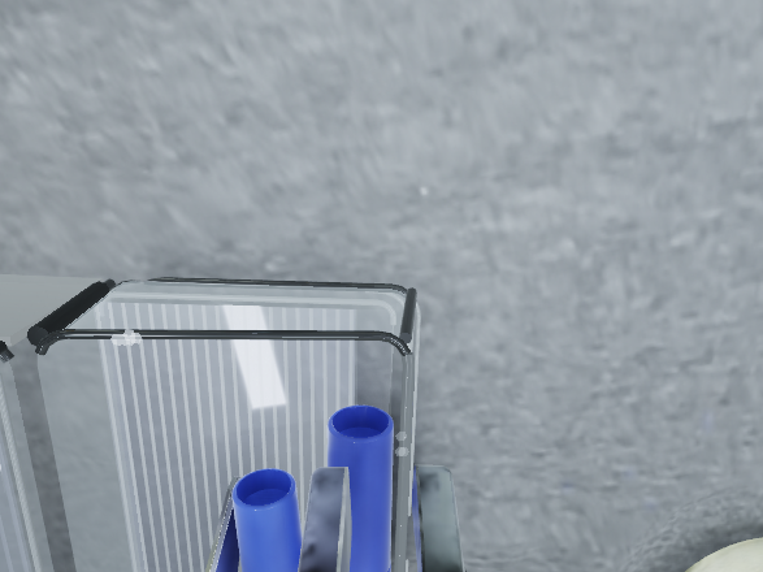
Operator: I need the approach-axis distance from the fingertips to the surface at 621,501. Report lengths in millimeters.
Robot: 34mm.
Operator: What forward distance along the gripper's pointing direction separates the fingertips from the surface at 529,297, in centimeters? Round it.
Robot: 5cm.
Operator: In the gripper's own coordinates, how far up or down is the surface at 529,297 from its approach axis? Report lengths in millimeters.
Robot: 18mm up.
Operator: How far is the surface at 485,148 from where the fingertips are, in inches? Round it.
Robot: 3in.
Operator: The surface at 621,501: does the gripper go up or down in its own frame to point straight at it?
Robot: Down.
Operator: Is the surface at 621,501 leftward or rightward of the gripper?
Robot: Right.
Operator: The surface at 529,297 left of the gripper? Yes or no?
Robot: No.
